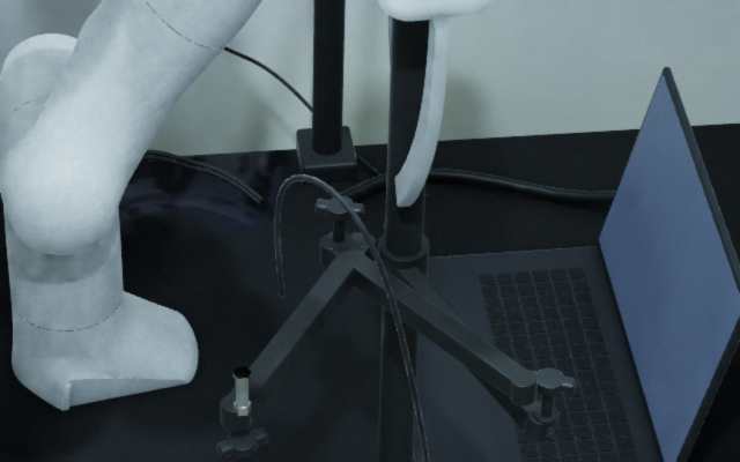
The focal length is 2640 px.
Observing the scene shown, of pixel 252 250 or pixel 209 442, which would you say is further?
pixel 252 250

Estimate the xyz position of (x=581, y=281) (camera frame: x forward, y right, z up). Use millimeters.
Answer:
(2735, 219, -52)

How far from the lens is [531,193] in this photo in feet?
9.38

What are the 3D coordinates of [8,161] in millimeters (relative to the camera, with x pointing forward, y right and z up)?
(2400, -329, 64)

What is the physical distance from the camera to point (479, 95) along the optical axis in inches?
123.33

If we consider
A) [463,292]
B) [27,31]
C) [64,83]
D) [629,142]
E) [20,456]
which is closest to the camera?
[64,83]

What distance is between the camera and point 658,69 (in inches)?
121.35

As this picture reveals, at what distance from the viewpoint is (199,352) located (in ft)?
8.75

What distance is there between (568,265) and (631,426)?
9.45 inches

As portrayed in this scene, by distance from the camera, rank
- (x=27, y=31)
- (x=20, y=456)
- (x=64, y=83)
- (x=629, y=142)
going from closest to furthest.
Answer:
(x=64, y=83) → (x=20, y=456) → (x=629, y=142) → (x=27, y=31)

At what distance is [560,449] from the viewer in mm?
2552

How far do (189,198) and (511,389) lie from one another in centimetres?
82.6

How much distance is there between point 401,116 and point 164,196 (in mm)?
742

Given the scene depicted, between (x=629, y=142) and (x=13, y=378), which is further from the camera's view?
(x=629, y=142)

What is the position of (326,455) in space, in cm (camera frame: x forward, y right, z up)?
(256.4, -4.2, -21.9)

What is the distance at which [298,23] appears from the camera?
308.6 centimetres

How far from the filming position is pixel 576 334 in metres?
2.67

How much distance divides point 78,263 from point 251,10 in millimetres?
324

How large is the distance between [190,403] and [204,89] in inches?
25.61

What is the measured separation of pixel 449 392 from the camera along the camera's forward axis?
2608 millimetres

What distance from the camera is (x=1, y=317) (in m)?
2.70

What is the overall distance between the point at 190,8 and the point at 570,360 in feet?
1.90

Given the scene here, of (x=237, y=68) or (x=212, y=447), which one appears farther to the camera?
(x=237, y=68)
